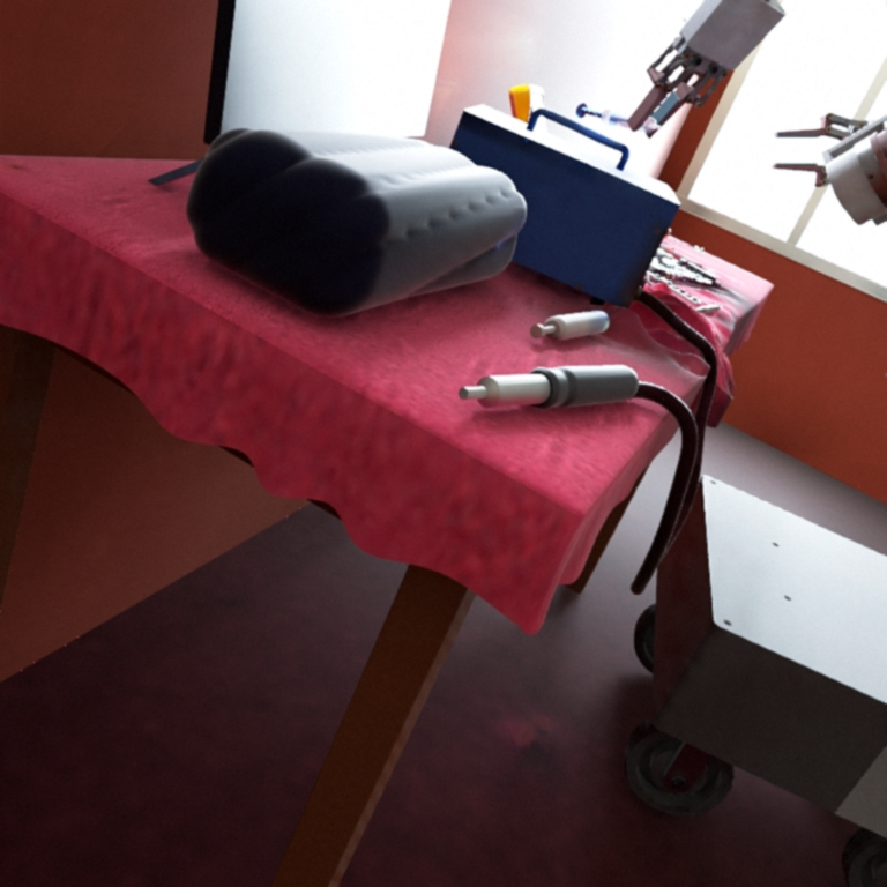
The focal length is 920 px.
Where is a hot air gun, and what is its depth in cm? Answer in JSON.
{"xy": [572, 389], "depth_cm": 66.6}
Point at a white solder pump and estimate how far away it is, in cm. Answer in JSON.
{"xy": [584, 325], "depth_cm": 86.3}
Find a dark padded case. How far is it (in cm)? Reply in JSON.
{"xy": [359, 214], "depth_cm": 61.2}
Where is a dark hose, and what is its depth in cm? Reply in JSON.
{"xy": [678, 498], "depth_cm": 80.5}
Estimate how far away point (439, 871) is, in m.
1.23
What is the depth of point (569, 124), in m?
1.02
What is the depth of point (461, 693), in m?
1.56
